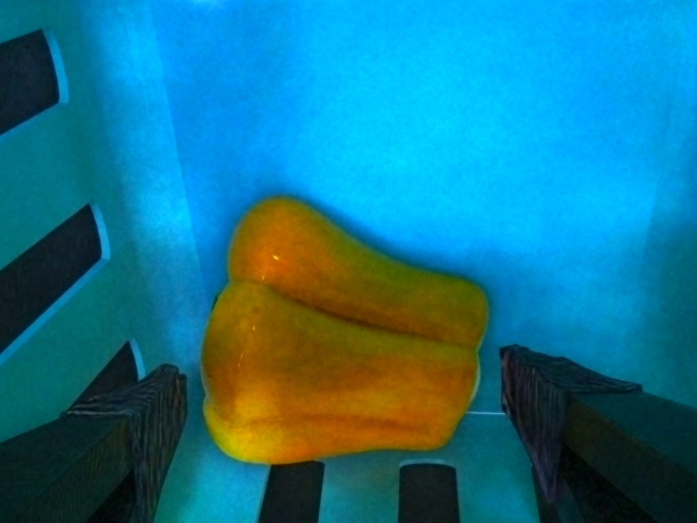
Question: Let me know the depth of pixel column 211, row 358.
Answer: 140 millimetres

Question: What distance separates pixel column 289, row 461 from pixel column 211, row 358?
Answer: 32 millimetres

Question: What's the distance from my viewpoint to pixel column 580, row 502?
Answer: 118 millimetres

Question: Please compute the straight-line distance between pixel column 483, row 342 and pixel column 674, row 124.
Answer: 61 millimetres

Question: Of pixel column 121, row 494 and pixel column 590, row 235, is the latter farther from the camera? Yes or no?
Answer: yes

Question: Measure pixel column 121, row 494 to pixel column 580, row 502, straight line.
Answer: 77 millimetres

